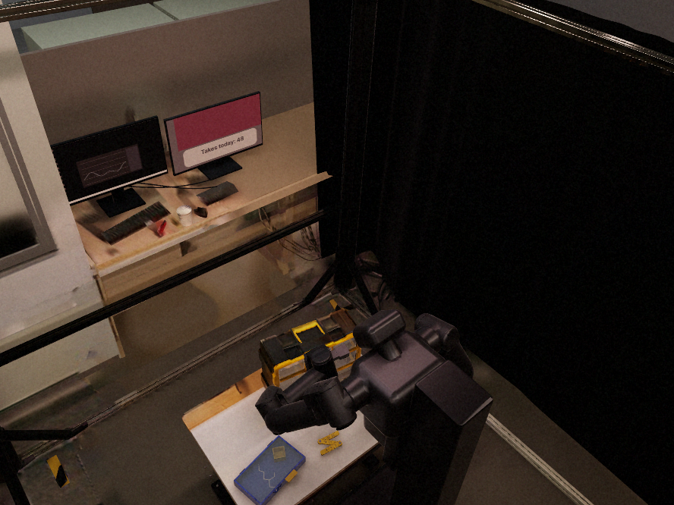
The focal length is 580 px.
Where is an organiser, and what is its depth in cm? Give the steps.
Pixel: (258, 481)
Edge pixels: (246, 495), (294, 447)
Apparent span = sqrt((294 - 246)**2 + (495 - 447)**2) = 68 px
Real span ~ 24.9 cm
Depth = focal length * real span / apparent span = 580 * 24.9 / 68 = 212.4 cm
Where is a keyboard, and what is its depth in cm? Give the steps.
Pixel: (155, 209)
Edge pixels: (105, 240), (165, 207)
Apparent span = sqrt((165 - 105)**2 + (240 - 207)**2) = 68 px
Real span ~ 37.0 cm
Depth = focal length * real span / apparent span = 580 * 37.0 / 68 = 315.6 cm
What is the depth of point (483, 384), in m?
3.330
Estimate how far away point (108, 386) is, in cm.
318.5
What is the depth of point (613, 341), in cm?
263.4
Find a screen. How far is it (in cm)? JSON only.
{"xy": [119, 148], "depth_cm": 299.8}
